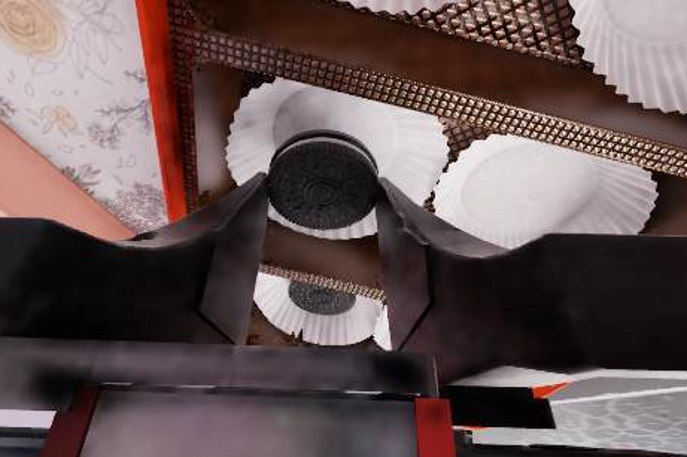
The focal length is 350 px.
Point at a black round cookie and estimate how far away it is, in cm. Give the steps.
Location: (324, 182)
Edge pixels: (267, 180), (380, 180)
Span in pixels = 380 - 267 = 113 px
Actual span ≈ 4.4 cm
Distance = focal length * actual span / span in pixels = 350 * 4.4 / 113 = 13.6 cm
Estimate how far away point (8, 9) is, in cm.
15.4
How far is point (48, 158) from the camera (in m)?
0.210
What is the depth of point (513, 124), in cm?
10.5
